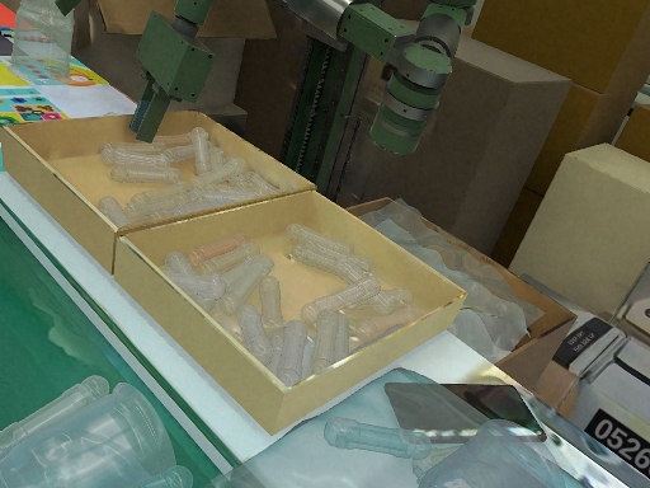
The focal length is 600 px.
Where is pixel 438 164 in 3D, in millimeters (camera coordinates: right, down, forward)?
(351, -245, 1845)

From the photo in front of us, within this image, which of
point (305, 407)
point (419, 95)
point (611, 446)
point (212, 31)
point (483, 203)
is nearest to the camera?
point (305, 407)

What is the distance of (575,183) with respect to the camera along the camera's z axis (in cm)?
187.6

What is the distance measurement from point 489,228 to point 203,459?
1.775 metres

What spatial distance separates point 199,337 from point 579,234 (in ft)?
5.364

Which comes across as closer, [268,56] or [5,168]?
[5,168]

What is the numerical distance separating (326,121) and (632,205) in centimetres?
97.9

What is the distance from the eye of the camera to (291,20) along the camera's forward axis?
2.121 metres

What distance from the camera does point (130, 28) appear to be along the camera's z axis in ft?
4.191

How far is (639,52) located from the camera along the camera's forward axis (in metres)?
2.110

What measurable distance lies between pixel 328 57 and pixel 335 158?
287 millimetres

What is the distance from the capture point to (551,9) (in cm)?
211.2

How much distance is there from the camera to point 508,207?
2164mm

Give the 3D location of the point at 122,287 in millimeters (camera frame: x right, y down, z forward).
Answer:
(-216, 47, 638)

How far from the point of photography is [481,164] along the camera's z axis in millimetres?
1765

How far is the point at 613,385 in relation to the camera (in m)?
1.619

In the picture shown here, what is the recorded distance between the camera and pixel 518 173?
2.048m

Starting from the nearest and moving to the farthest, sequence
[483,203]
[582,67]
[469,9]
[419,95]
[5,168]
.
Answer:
[419,95] → [5,168] → [469,9] → [483,203] → [582,67]

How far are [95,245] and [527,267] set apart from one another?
5.511 feet

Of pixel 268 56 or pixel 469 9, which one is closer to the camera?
pixel 469 9

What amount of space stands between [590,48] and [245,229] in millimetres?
1763

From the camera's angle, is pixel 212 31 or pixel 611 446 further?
pixel 611 446

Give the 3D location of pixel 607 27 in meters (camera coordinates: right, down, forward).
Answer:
(0.947, -0.726, 2.004)
